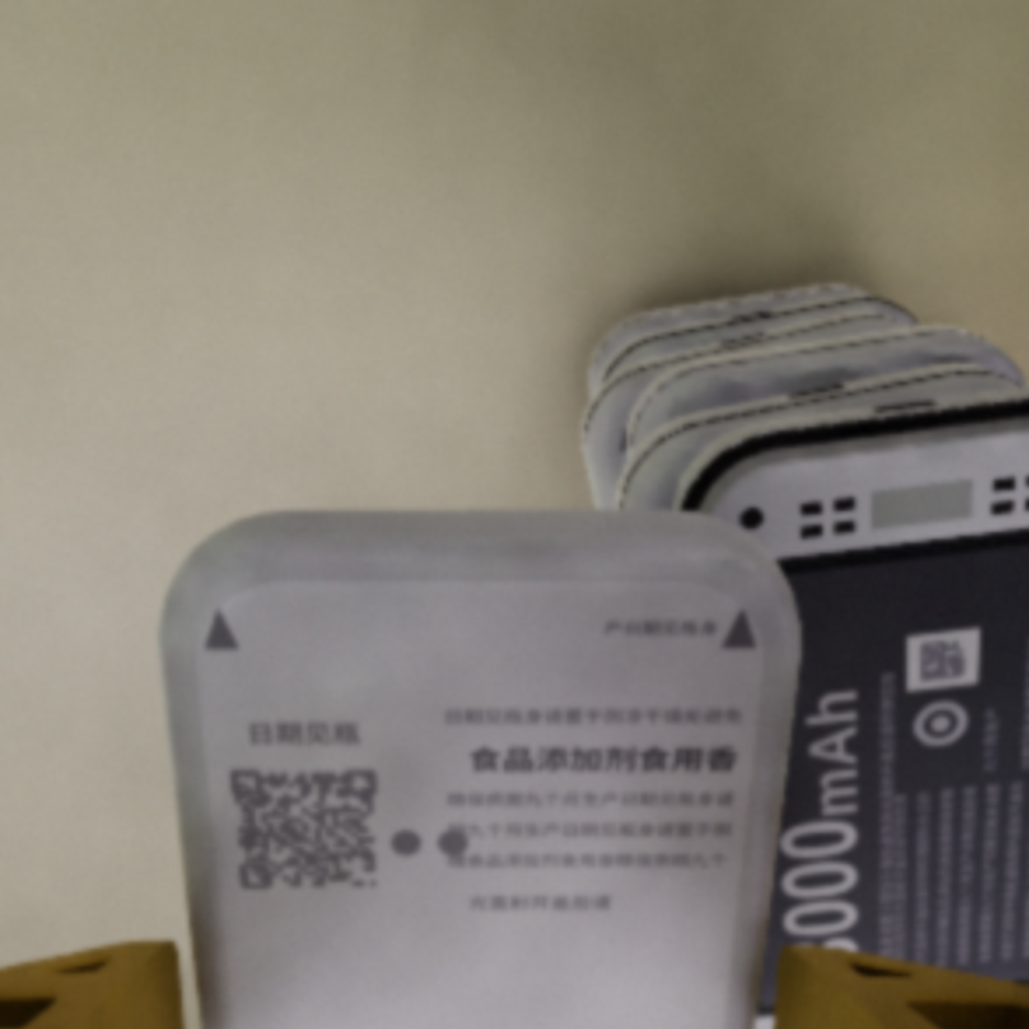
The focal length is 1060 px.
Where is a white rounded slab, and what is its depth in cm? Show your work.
Pixel: (439, 904)
Opposite edges: (189, 917), (765, 917)
Apparent size = 765 − 189 = 576 px
Real size ≈ 5.7 cm
Depth = focal length × real size / apparent size = 1060 × 5.7 / 576 = 10.5 cm
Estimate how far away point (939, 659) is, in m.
0.137
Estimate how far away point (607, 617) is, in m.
0.094
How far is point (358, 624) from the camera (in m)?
0.094
